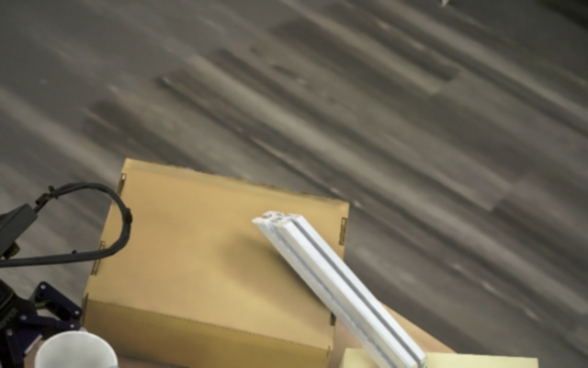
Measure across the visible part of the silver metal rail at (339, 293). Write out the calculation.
Actual size ≈ 5.2 cm
Edge pixels: (326, 306), (358, 278)
Size in the image = sqrt((358 - 326)^2 + (306 - 278)^2) = 43 px
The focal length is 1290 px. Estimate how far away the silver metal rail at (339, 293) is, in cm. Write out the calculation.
Depth = focal length * actual size / size in the image = 1290 * 5.2 / 43 = 156.0 cm
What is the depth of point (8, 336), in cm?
138.1
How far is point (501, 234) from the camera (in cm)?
313.7
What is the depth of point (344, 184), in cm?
315.6
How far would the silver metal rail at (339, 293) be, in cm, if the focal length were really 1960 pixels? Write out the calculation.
Depth = focal length * actual size / size in the image = 1960 * 5.2 / 43 = 237.0 cm
